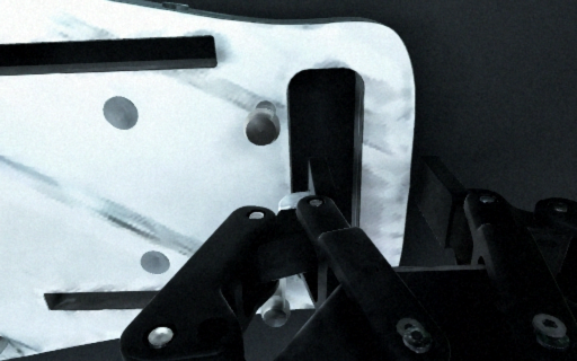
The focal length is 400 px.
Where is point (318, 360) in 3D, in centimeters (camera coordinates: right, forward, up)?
(0.6, 7.5, -3.4)

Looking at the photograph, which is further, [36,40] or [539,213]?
[36,40]

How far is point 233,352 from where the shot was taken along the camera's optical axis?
7.7cm

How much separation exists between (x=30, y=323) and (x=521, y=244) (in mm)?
217

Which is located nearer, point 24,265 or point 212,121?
point 212,121

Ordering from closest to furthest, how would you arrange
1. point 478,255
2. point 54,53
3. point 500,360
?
1. point 500,360
2. point 478,255
3. point 54,53

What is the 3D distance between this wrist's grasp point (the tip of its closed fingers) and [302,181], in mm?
33

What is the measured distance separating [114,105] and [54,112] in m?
0.023

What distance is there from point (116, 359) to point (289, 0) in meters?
0.220

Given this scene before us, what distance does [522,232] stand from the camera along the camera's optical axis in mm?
99

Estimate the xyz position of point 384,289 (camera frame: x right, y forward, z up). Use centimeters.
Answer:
(2.0, 8.2, -2.2)

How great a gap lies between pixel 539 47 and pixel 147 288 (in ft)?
0.650

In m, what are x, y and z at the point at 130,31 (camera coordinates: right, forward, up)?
(-0.055, 0.140, 0.052)

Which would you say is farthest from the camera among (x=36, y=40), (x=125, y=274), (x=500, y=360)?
(x=125, y=274)

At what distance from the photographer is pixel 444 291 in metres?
0.091

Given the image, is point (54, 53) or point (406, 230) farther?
point (406, 230)

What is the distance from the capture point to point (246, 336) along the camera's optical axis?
0.759 ft

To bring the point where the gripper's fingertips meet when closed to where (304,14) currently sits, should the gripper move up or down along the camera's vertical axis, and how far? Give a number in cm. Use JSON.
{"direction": "up", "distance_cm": 6.3}

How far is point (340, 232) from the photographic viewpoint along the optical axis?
10.1 centimetres

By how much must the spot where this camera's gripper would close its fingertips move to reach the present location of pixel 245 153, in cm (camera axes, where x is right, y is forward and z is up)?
(-5.2, -1.1, 0.8)

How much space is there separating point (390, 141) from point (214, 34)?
0.076 metres

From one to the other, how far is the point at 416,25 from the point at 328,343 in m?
0.130

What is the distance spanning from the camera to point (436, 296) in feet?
0.293

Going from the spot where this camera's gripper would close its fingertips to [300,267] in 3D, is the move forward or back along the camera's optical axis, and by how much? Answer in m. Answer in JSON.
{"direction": "back", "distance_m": 0.046}

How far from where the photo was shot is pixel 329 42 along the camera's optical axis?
0.141 m

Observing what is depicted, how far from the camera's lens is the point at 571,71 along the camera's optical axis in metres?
0.166

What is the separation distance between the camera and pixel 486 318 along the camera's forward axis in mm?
83
